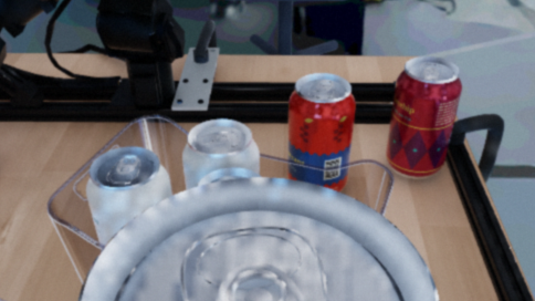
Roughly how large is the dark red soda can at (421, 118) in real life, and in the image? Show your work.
Physical span: about 13.0 cm
Opposite edges: (408, 177), (435, 57)
Span in the image = sqrt((435 - 408)^2 + (177 - 57)^2) = 123 px
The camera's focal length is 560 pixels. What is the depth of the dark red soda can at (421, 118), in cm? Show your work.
Distance = focal length * physical span / span in the image = 560 * 13.0 / 123 = 59.2 cm
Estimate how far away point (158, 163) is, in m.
0.436
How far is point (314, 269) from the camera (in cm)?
9.2
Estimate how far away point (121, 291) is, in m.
0.092
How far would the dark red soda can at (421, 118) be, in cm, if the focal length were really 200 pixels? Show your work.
Distance = focal length * physical span / span in the image = 200 * 13.0 / 123 = 21.1 cm
